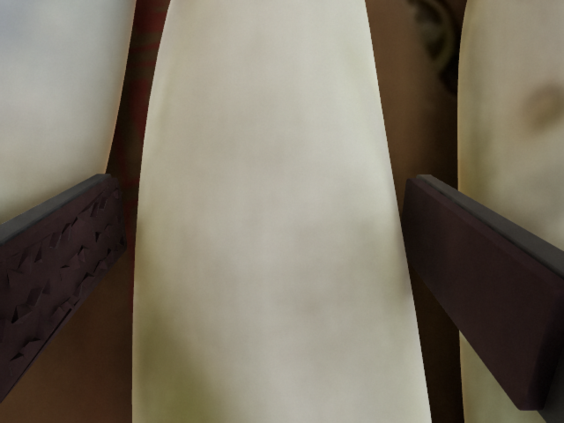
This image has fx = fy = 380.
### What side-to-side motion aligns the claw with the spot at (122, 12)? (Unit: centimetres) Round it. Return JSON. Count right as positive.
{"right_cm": -4}

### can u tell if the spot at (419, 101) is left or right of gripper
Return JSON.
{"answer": "right"}

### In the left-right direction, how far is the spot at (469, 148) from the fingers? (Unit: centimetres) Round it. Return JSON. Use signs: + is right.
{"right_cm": 6}

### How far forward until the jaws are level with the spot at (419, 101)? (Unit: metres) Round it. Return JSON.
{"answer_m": 0.06}

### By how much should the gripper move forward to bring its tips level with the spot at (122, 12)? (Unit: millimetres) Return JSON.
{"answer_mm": 36}

